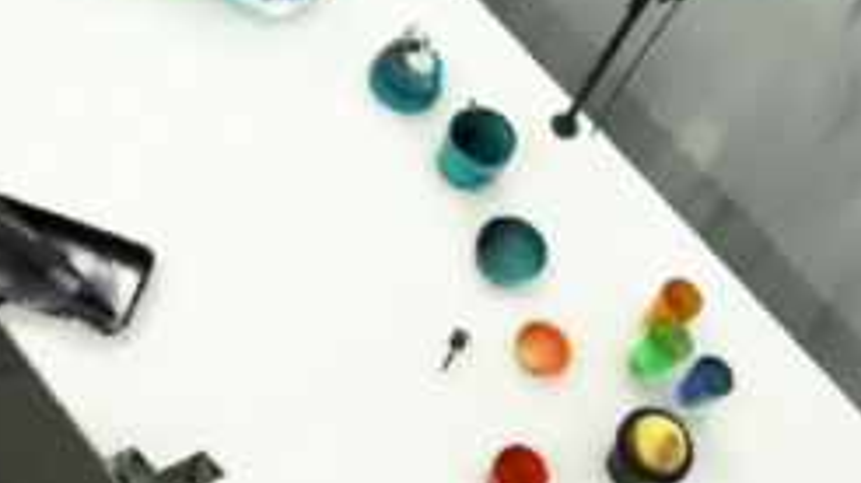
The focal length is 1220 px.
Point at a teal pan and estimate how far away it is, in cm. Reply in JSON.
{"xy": [509, 246], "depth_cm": 181.3}
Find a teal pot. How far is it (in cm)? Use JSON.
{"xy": [470, 166], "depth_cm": 178.6}
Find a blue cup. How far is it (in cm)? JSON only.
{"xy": [701, 383], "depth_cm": 175.2}
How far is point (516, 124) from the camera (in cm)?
193.8
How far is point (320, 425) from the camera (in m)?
1.594
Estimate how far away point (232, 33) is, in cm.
187.3
